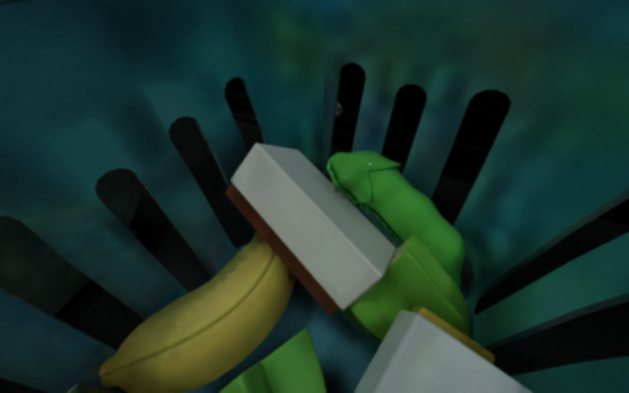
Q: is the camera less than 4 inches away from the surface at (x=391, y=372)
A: Yes
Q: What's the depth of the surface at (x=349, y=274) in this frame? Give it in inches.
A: About 3.6 inches
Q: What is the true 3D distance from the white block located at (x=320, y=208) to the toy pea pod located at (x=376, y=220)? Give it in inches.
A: About 1.8 inches
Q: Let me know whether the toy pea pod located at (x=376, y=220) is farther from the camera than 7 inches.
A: No
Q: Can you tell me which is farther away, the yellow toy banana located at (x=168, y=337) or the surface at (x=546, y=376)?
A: The yellow toy banana located at (x=168, y=337)
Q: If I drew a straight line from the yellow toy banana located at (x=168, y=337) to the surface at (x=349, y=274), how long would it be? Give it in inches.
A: About 2.7 inches
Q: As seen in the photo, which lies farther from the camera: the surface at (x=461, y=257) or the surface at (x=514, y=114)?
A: The surface at (x=461, y=257)
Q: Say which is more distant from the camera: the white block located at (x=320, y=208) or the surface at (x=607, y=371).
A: The white block located at (x=320, y=208)
